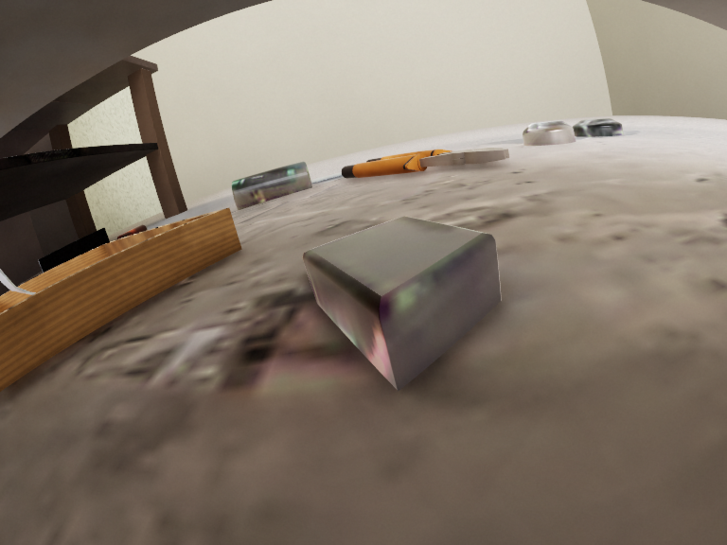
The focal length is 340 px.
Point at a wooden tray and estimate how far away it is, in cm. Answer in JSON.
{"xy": [215, 237], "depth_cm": 17.2}
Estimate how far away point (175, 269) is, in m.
0.15
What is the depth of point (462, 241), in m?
0.07
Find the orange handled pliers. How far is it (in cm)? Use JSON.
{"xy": [416, 158], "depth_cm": 31.4}
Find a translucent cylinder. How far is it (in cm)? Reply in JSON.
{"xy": [288, 180], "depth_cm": 41.8}
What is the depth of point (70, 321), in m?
0.10
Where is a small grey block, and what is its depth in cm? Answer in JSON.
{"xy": [421, 268], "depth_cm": 6.0}
